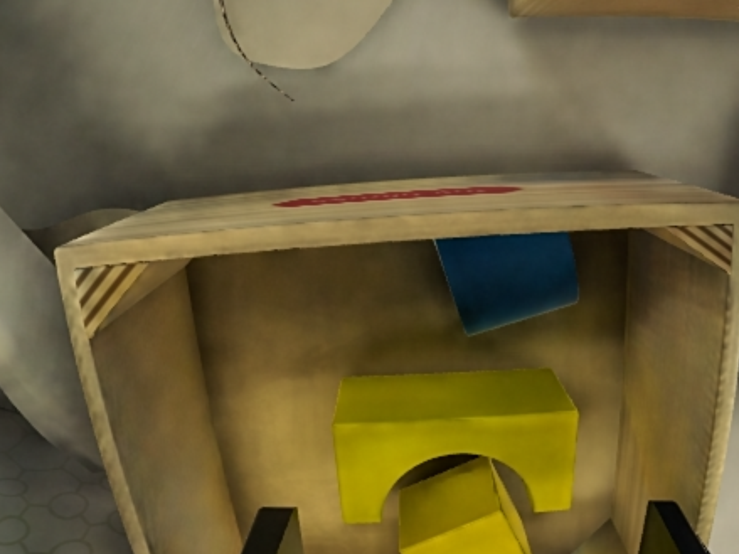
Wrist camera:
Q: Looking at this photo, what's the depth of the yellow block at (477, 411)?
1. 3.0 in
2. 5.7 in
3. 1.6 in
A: 2
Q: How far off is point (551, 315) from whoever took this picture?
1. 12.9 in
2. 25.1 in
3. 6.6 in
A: 3
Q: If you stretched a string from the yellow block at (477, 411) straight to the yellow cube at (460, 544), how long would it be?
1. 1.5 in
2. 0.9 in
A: 1
